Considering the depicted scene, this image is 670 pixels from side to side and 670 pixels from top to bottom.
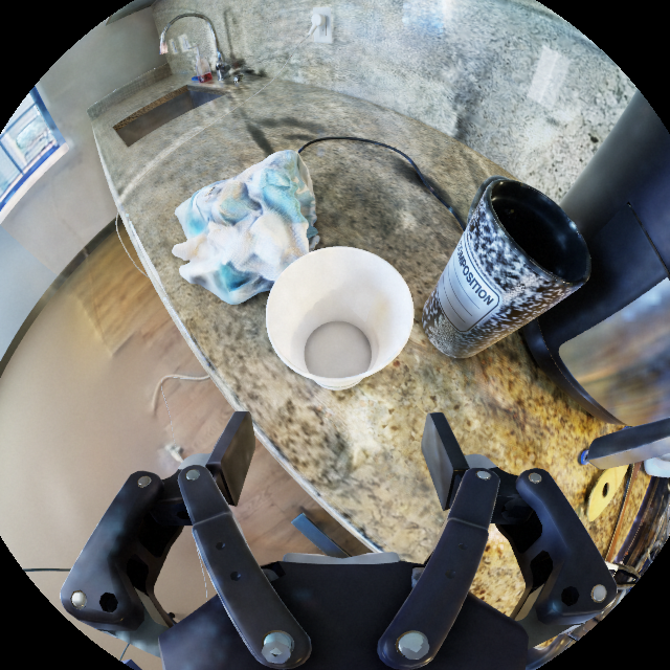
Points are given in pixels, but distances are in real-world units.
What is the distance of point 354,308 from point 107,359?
1.594 metres

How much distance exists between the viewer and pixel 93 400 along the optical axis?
3.438 ft

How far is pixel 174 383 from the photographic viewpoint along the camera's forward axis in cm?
110.1

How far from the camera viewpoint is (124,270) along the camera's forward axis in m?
1.353

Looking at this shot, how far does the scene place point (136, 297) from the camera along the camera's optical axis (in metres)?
1.274

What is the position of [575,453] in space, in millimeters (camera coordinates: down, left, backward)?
(143, -290, -210)

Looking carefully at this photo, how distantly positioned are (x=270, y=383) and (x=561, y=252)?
10.78 inches

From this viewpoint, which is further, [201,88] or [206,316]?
[201,88]

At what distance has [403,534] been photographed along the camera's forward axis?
194 millimetres

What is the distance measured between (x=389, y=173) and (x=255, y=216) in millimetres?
244

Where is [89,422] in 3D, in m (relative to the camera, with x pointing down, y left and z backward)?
(0.488, 1.370, -1.001)

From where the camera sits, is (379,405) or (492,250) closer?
(492,250)

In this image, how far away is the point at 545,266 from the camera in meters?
0.163

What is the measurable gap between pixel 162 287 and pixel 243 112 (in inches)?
20.64

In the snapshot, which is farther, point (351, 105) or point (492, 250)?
point (351, 105)

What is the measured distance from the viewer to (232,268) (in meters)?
0.251

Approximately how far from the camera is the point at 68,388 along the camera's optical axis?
106.0 cm
